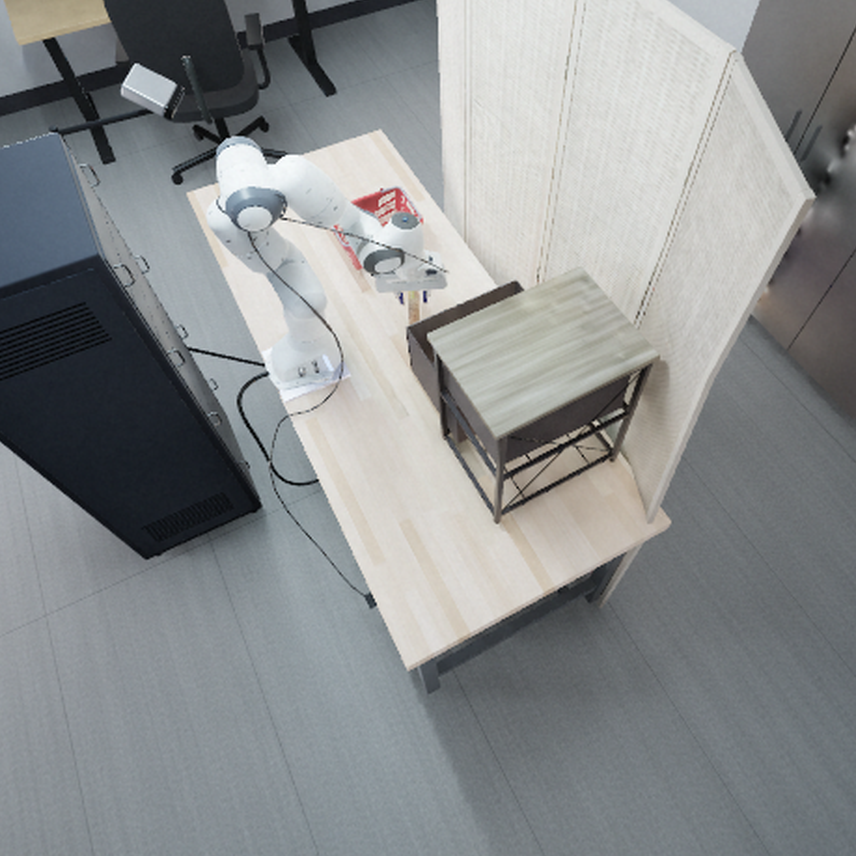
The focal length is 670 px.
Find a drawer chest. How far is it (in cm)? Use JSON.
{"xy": [493, 353], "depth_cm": 143.4}
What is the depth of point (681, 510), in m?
2.589
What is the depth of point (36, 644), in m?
2.335
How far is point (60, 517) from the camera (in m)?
2.581
